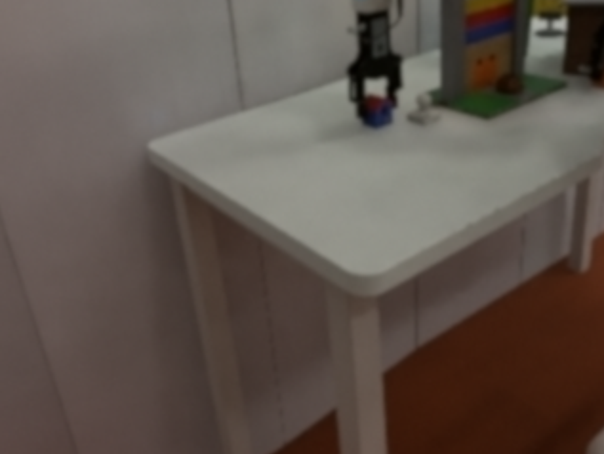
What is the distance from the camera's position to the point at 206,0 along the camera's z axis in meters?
0.93

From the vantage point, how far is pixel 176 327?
1.11 meters

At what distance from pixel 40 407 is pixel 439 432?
797mm

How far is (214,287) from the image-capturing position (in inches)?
41.02

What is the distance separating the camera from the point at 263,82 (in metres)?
1.04

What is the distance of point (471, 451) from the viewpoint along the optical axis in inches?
52.64

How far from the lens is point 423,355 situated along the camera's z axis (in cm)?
158.8

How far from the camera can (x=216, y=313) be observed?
106.4 centimetres

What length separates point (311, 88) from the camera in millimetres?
1104

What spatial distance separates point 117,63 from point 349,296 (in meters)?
0.49

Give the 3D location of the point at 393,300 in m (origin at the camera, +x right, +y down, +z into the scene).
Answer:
(0.208, 0.160, 1.477)

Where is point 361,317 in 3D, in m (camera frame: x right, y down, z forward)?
(0.062, 0.092, 0.684)
